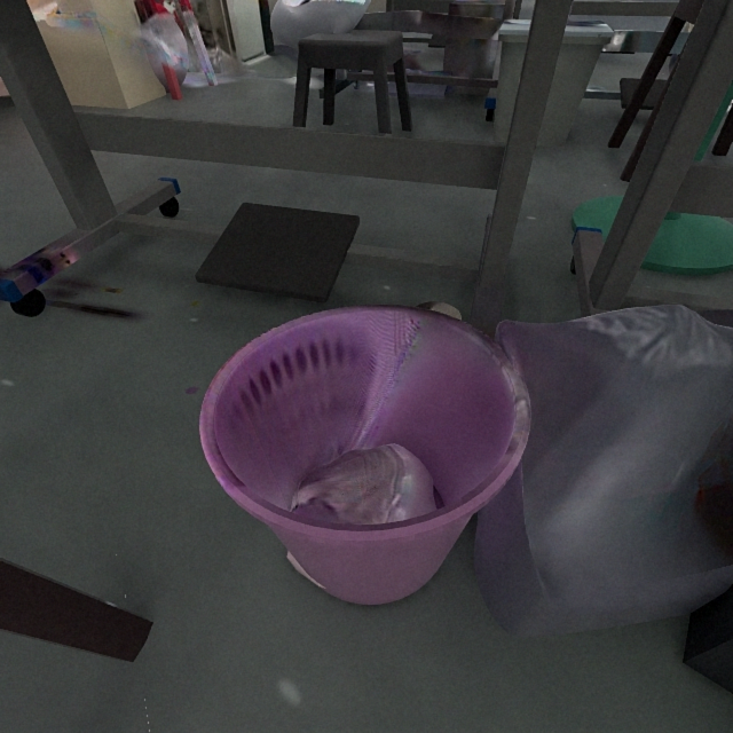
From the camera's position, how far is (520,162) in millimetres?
608

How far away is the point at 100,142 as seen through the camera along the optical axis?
2.890 feet

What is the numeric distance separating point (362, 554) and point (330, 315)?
0.246 metres

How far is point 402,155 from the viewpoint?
0.732m

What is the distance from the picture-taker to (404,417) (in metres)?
0.548

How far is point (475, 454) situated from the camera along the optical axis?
0.452m

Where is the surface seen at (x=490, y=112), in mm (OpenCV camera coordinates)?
(527, -1075, 1803)

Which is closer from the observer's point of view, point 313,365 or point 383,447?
point 313,365

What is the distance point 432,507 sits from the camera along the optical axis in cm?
49.1

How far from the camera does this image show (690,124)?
51.3cm

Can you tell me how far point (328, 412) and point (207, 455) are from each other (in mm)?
225

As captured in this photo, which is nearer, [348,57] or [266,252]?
[266,252]

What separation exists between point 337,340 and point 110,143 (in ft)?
2.503

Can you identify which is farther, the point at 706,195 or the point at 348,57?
the point at 348,57

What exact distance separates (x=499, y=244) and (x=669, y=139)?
0.805 feet

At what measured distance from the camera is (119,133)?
85.4cm

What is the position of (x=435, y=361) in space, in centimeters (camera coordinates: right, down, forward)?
(7.8, -0.6, 47.7)

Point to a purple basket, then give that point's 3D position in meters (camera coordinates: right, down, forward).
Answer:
(324,409), at (-0.052, 0.054, 0.531)
